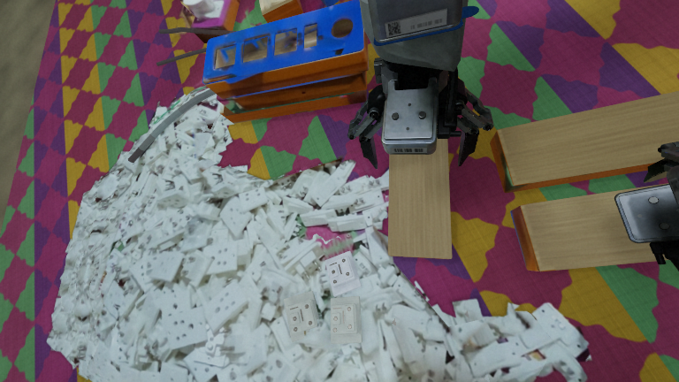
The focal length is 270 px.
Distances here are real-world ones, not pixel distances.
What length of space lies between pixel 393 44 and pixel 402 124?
0.056m

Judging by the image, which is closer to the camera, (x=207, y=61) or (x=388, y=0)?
(x=388, y=0)

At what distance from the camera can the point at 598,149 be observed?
1.026 feet

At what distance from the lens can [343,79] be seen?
38.9cm

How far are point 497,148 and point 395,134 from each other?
224mm

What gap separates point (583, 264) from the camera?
29.2cm

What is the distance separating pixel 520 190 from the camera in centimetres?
35.8

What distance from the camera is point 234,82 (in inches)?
15.54

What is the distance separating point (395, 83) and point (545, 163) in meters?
0.231

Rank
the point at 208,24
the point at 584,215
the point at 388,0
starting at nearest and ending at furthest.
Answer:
the point at 388,0 < the point at 584,215 < the point at 208,24

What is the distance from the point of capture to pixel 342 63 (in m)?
0.357

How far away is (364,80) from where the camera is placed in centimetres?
39.6

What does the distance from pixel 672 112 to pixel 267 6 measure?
0.638 metres

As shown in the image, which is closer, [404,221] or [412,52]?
[412,52]

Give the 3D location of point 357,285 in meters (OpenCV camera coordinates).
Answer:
(0.024, 0.125, 0.361)

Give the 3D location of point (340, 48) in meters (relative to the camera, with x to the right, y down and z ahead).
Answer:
(0.002, -0.180, 0.342)

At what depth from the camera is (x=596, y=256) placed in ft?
0.952

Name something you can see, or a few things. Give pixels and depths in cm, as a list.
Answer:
- blue-topped orange box [281, 95]: 42.7 cm
- white switch [347, 314]: 33.9 cm
- blue slab [324, 23]: 35.9 cm
- long wooden block [407, 226]: 35.2 cm
- white socket [340, 275]: 36.6 cm
